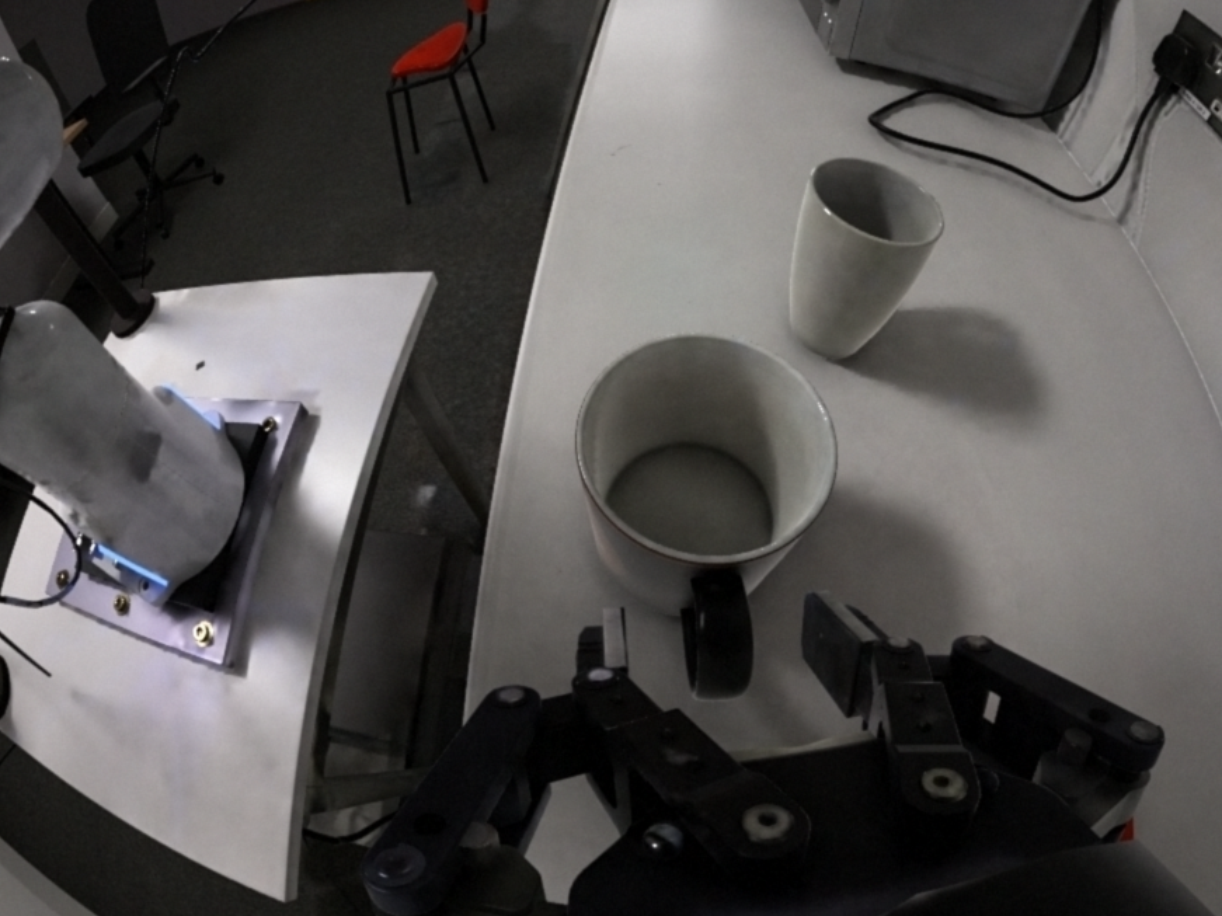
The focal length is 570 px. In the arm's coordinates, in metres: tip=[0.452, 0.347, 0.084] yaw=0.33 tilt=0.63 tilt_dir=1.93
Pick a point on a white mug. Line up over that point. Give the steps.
White mug: pixel (871, 222)
Where the gripper would land: (712, 629)
Error right in the picture: about 0.121 m
Error up in the picture: about 0.211 m
Picture right, in the arm's axes = (cos(yaw), sin(yaw)) = (cos(0.33), sin(0.33)) = (0.946, 0.324)
Picture up, in the arm's axes = (-sin(yaw), cos(yaw)) = (-0.324, 0.946)
Move = error right * picture right + error up * picture up = 0.121 * (0.946, 0.324) + 0.211 * (-0.324, 0.946) = (0.046, 0.239) m
Target = tip + move = (0.452, 0.347) + (0.046, 0.239) = (0.498, 0.586) m
Length of the move = sqrt(0.046^2 + 0.239^2) = 0.243 m
Lined up to begin with (within 0.02 m)? 0.243 >= 0.02, so no
